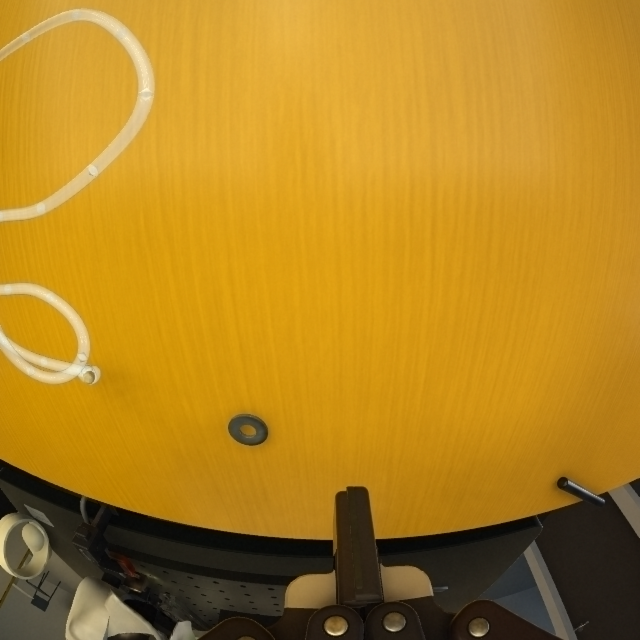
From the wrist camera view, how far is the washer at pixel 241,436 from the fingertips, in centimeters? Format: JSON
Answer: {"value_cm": 7.8}
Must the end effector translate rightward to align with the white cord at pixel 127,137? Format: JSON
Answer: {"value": false}
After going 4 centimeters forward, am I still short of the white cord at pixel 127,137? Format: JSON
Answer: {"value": true}
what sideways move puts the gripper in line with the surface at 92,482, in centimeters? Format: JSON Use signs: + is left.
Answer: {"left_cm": 18.3}
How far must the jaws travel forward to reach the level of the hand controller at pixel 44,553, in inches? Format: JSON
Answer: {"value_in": 1.0}
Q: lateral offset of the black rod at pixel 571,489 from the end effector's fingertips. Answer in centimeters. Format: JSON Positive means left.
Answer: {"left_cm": -18.7}
